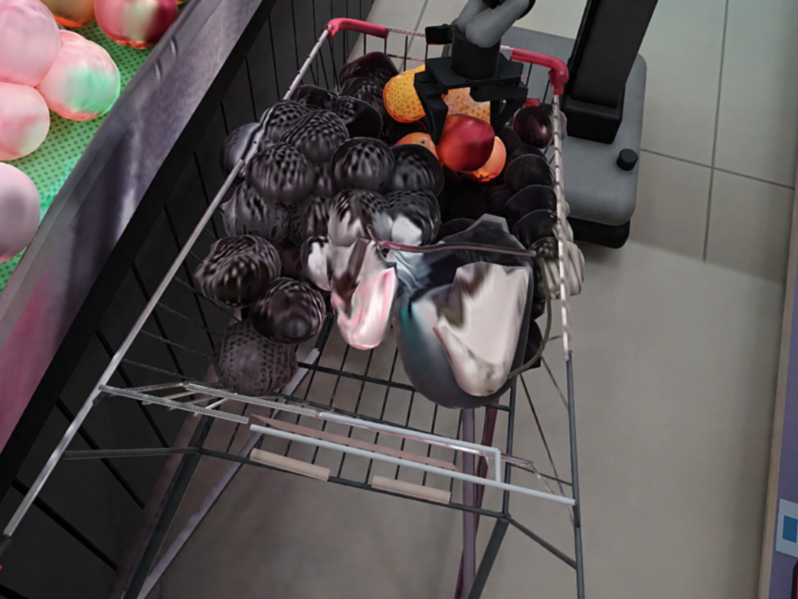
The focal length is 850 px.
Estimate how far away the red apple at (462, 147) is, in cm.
107.0
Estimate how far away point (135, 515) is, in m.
1.345
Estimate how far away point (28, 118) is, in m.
0.782
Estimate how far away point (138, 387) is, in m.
0.861
